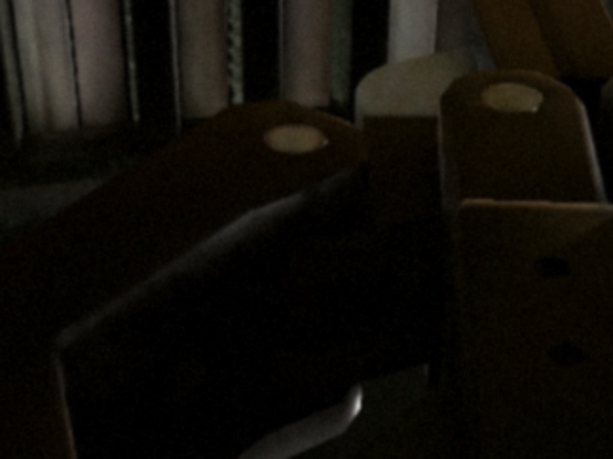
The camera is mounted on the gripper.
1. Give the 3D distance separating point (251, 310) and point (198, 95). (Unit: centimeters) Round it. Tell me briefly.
Around 28cm, point to point.
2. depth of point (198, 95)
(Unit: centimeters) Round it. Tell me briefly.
Somewhere near 41cm.
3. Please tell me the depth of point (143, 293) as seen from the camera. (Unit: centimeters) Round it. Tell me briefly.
Approximately 11cm.
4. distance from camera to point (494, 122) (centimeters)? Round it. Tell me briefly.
Maybe 12cm.
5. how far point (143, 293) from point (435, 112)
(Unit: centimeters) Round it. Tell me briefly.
About 4cm apart.
